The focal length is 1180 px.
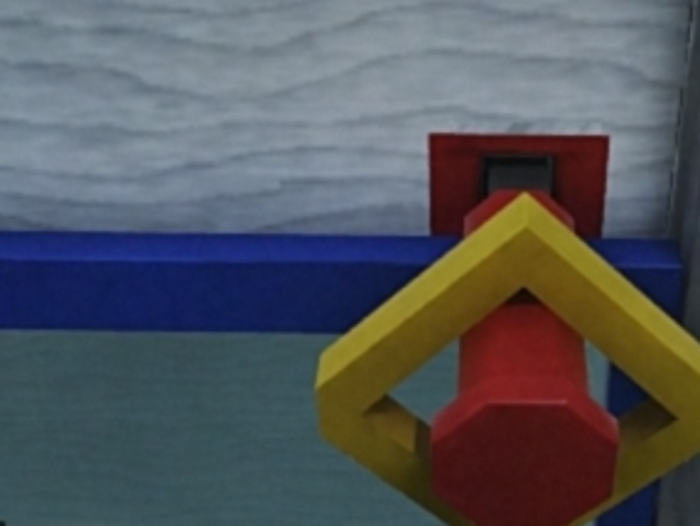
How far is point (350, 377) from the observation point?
13.7 cm

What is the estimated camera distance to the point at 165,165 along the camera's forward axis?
0.165 metres

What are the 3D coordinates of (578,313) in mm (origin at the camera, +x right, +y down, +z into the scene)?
(25, 6, 129)

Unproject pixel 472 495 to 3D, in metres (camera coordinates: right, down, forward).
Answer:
(0.013, 0.024, 0.121)

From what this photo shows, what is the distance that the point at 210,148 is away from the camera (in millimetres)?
163

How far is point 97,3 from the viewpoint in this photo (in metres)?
0.154

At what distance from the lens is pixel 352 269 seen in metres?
0.161

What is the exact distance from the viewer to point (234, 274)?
0.536ft

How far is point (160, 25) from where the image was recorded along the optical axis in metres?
0.155

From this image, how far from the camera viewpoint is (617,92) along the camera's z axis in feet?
0.500

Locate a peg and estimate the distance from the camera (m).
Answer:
(556,436), 0.115 m
